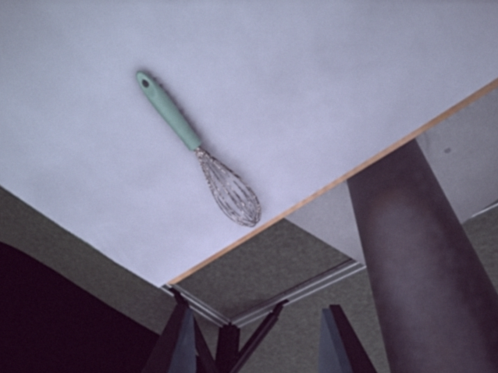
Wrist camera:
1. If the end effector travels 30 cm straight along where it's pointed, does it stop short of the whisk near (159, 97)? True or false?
true
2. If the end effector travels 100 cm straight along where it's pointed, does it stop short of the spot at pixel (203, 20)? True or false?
false
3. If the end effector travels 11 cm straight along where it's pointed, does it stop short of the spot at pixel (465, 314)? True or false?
true
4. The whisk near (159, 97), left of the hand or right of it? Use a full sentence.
Relative to the end effector, the whisk near (159, 97) falls on the left.
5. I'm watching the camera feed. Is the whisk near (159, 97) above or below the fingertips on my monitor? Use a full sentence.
In the picture, the whisk near (159, 97) is above the fingertips.
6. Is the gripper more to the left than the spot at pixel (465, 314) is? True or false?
true
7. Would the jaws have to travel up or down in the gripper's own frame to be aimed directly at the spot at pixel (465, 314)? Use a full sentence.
For pointing at the spot at pixel (465, 314), the required vertical shift in the gripper's own frame is down.
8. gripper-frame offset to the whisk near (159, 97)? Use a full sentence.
In the end effector's own frame, reaching the whisk near (159, 97) takes a move of 12.8 cm to the left, 8.4 cm up and 42.3 cm forward.
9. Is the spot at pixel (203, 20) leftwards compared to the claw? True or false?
true
